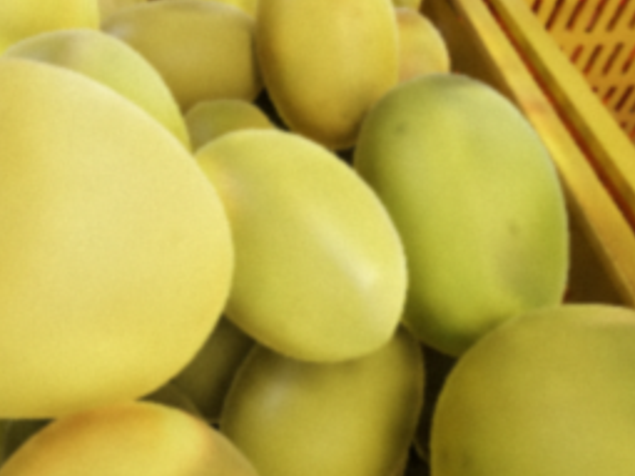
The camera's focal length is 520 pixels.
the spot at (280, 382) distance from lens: 14.9cm
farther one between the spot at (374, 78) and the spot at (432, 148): the spot at (374, 78)
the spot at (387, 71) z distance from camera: 19.2cm
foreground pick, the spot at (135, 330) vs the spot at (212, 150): the spot at (135, 330)
